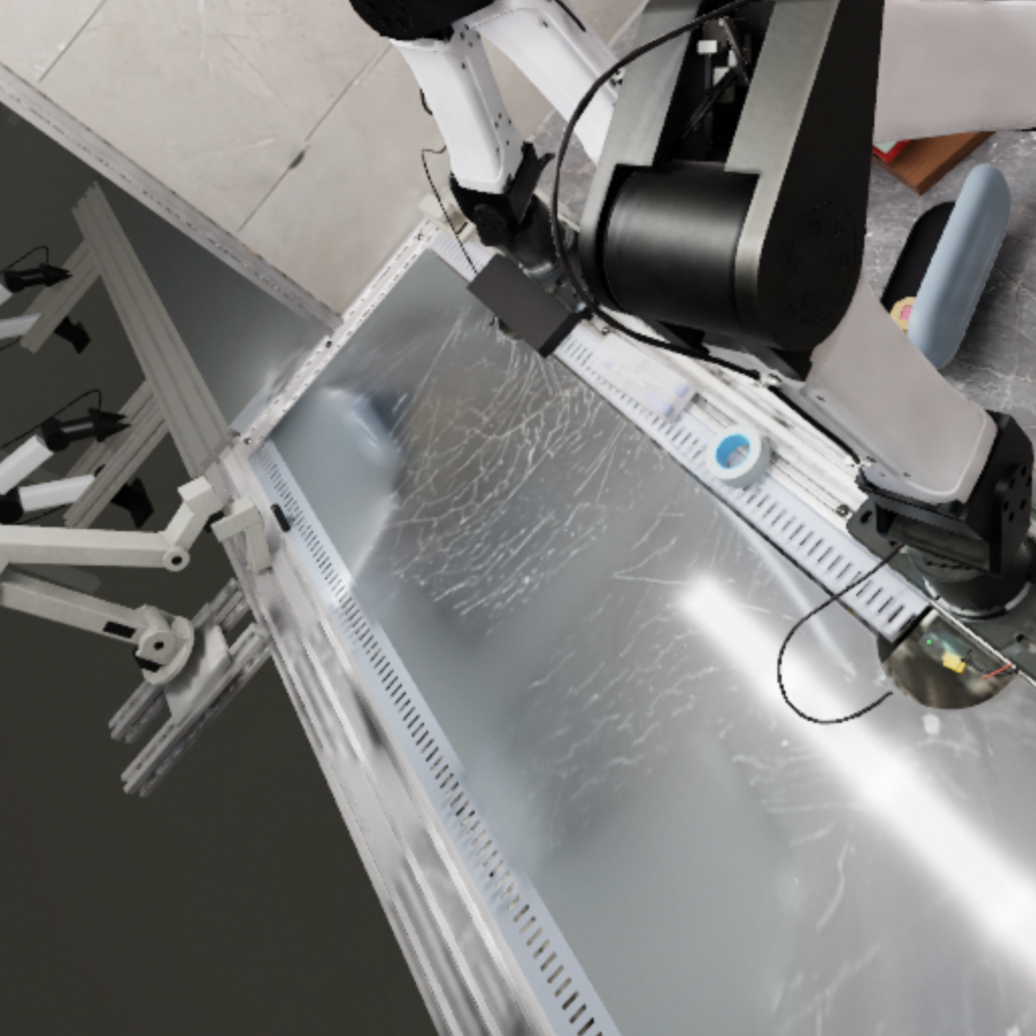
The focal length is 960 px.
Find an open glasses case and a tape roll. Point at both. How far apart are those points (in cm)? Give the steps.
Open glasses case: pixel (944, 267), depth ≈ 69.8 cm
Tape roll: pixel (730, 475), depth ≈ 79.4 cm
Difference in the image plane ≈ 20.7 cm
Depth difference = 79.4 − 69.8 = 9.6 cm
Total distance = √(difference in the image plane² + depth difference²) = √(20.7² + 9.6²) = 22.8 cm
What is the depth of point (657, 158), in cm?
35.9
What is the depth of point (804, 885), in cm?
63.9
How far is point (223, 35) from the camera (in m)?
1.067
